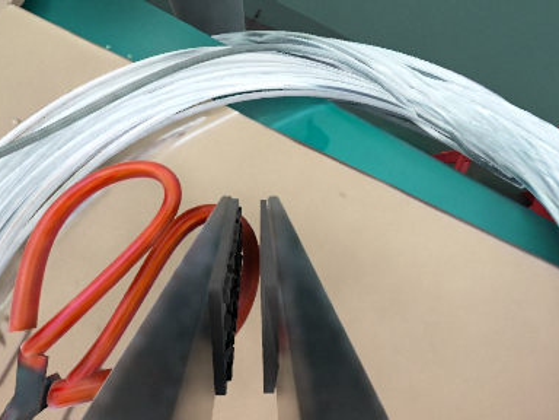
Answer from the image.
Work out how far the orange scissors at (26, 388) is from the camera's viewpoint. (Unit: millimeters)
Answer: Approx. 69 mm
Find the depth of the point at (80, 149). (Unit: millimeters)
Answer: Approx. 135 mm
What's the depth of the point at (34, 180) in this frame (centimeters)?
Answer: Approx. 13.0 cm
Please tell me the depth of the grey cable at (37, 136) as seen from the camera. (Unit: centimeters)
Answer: Approx. 10.0 cm
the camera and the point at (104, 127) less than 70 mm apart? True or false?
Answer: False
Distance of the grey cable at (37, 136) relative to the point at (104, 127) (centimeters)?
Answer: Approx. 4.1 cm
